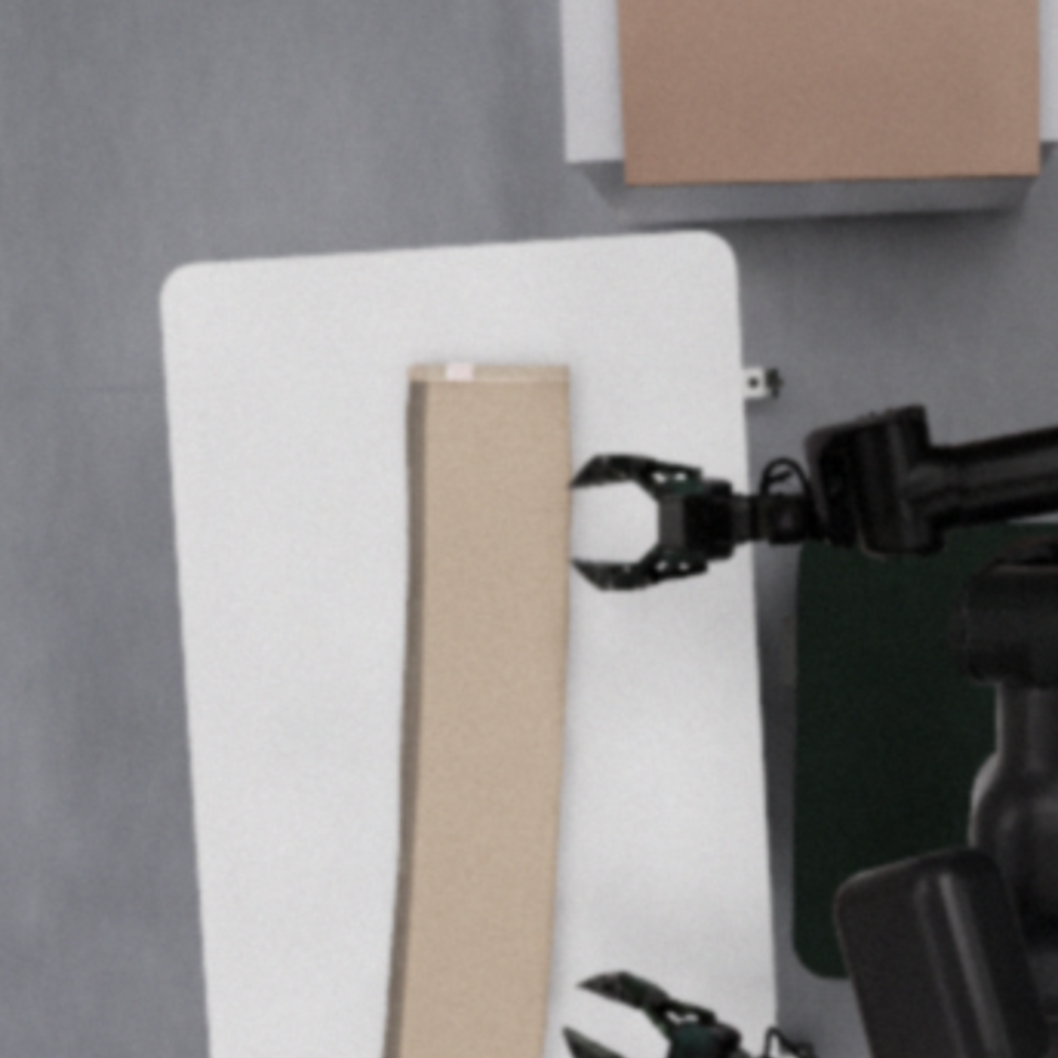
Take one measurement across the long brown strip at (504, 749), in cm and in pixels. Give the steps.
True span ≈ 17.2 cm
Endpoints: (400, 746), (562, 752)
Apparent span = √((562 - 400)² + (752 - 746)²) = 162 px
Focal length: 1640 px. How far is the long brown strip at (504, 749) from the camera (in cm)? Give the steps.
Depth = focal length · true span / apparent span = 1640 · 17.2 / 162 = 174.1 cm
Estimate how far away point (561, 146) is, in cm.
246.4
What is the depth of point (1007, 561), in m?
1.205
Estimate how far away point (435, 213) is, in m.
2.482
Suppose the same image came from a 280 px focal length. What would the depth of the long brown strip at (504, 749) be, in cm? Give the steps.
Depth = focal length · true span / apparent span = 280 · 17.2 / 162 = 29.7 cm
